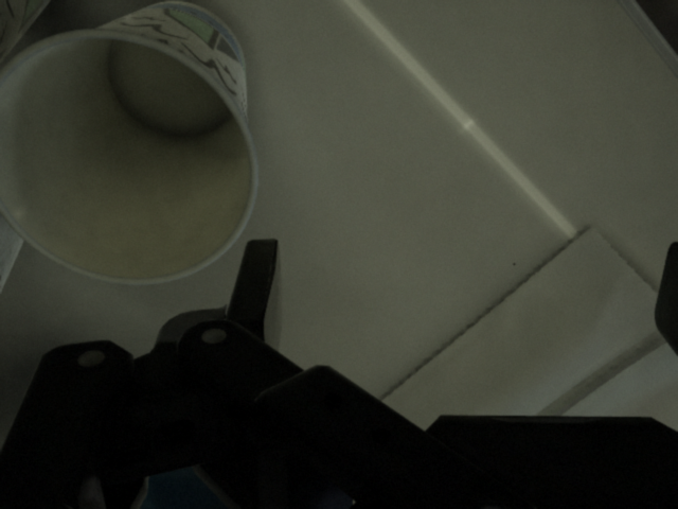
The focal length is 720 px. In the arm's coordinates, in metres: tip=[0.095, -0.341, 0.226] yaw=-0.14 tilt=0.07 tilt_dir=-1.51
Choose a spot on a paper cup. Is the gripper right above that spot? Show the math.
Paper cup: at (171, 180)
Where the gripper would land: (398, 51)
Offset right in the picture: about -0.098 m
Offset up in the picture: about -0.040 m
Picture right, in the arm's axes = (cos(yaw), sin(yaw)) = (cos(-0.14), sin(-0.14)) = (0.990, -0.140)
Picture up, in the arm's axes = (-sin(yaw), cos(yaw)) = (0.140, 0.990)
Move = offset right * picture right + offset up * picture up = -0.098 * (0.990, -0.140) + (-0.040) * (0.140, 0.990) = (-0.103, -0.026) m
Target = tip + move = (0.095, -0.341) + (-0.103, -0.026) = (-0.008, -0.367) m
Distance to move = sqrt((-0.103)^2 + (-0.026)^2) = 0.106 m
Lined up (within 0.02 m)? 0.106 >= 0.02, so no
